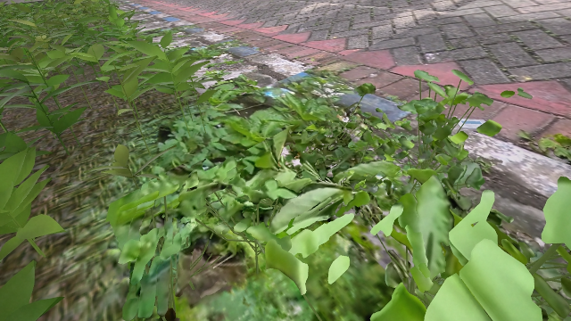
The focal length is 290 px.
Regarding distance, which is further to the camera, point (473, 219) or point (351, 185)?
point (351, 185)

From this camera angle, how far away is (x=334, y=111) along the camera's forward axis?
583 mm

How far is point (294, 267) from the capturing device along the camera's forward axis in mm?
146

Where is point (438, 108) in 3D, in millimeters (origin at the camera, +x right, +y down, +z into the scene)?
(195, -66, 374)

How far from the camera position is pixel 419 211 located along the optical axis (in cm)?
18.1

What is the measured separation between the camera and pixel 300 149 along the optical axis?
48.5 centimetres

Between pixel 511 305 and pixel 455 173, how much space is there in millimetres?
370

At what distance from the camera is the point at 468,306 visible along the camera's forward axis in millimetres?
64

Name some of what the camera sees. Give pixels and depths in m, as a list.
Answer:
- green leafy weed (426, 110): 0.313 m

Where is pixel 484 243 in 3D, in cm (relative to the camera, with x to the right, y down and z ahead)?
(5.2, 2.2, 7.6)

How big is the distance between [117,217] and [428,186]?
0.228m

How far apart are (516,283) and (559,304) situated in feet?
0.592

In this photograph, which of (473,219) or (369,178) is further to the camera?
(369,178)

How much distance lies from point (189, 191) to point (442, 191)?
7.49 inches

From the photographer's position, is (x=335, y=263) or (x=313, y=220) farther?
(x=313, y=220)

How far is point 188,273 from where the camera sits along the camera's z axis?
0.276m

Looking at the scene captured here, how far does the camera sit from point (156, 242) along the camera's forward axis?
6.30 inches

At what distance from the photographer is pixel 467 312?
6.3 centimetres
